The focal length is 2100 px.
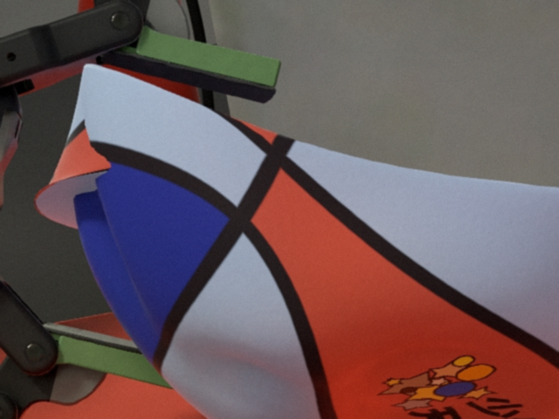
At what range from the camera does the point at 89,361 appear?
54.7 cm

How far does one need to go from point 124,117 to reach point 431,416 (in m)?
0.112

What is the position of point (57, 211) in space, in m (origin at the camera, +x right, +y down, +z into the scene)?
(-0.059, 0.001, 0.559)

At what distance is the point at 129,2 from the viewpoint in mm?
553

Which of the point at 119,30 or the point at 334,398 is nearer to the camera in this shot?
the point at 334,398

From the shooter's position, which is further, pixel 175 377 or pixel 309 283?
pixel 175 377

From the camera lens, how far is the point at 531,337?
0.504m

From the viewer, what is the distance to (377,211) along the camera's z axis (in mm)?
491

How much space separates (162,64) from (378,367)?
10.5 cm

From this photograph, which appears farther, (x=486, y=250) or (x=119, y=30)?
(x=119, y=30)

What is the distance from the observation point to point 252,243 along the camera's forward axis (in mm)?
490

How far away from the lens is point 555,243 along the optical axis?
0.503 metres

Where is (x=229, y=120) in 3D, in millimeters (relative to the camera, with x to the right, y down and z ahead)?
(-12, -21, 495)

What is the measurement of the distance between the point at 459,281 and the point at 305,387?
46mm

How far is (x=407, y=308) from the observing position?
490mm

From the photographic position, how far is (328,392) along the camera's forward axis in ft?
1.667

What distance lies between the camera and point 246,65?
0.554 m

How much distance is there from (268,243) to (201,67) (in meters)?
0.081

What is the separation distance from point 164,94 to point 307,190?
0.042 metres

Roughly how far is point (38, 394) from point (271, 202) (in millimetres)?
98

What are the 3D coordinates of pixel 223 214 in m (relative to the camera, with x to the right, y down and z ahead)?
(-0.013, 0.001, 0.492)
